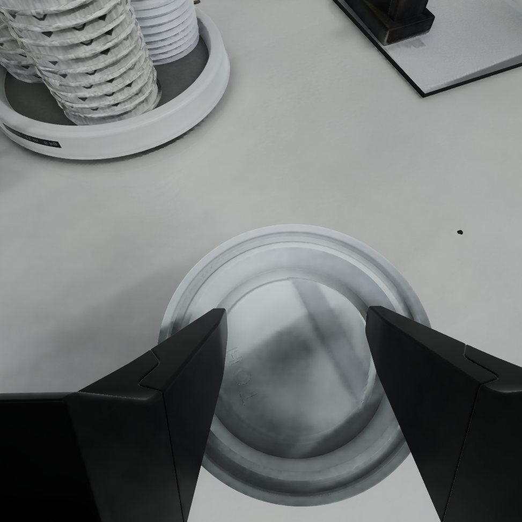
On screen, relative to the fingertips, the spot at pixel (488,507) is lower.
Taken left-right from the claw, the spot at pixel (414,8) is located 148 millimetres to the right.
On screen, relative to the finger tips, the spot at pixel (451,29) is higher.
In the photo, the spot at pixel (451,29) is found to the right of the gripper.
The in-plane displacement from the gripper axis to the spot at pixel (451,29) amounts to 203 millimetres to the right and 176 millimetres up.
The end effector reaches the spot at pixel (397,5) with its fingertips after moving 126 millimetres to the right, 187 millimetres up and 323 millimetres forward.
